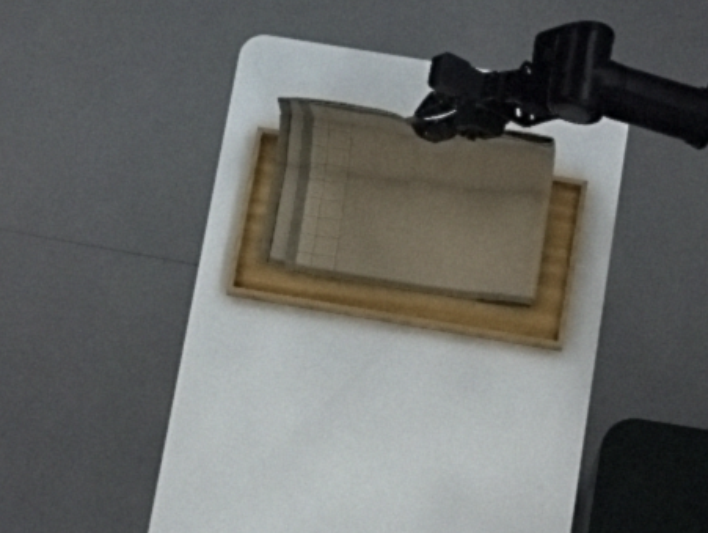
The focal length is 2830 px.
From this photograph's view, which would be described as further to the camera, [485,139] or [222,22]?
[222,22]

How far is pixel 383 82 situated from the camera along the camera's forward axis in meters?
4.277

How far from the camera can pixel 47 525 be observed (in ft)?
16.027

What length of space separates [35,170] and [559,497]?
1403 millimetres

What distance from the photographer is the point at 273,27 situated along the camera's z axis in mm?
5150

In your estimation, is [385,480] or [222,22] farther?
[222,22]

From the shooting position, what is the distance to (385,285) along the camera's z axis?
4.168m

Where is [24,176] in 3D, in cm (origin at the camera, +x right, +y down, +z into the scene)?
(-59.2, -16.1, 506.8)

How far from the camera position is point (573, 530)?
15.583 ft

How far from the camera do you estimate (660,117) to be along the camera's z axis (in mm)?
3795

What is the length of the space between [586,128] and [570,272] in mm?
239

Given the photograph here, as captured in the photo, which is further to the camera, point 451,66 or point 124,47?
point 124,47

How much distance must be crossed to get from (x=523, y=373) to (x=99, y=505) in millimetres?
1049

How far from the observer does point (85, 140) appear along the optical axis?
5088 mm

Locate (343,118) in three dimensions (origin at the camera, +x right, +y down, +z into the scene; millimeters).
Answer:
(-16, -217, 4154)

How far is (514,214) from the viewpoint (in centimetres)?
419.1

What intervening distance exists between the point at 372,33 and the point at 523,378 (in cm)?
118.1
